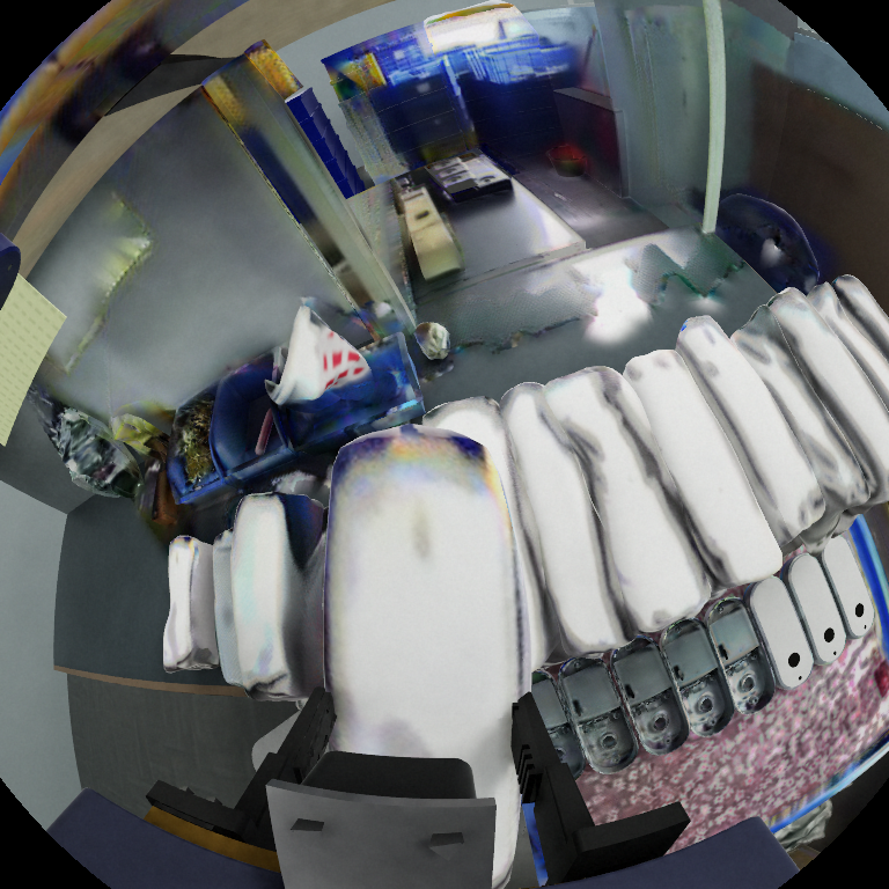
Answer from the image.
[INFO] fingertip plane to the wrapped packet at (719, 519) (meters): 0.09
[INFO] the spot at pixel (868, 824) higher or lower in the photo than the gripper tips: lower
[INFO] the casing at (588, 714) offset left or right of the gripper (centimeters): 19 to the right
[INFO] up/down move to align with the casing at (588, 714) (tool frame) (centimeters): 26 down
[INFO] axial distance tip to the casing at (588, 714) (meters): 0.24
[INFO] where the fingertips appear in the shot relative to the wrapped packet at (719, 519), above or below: below
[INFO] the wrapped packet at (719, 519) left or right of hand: right
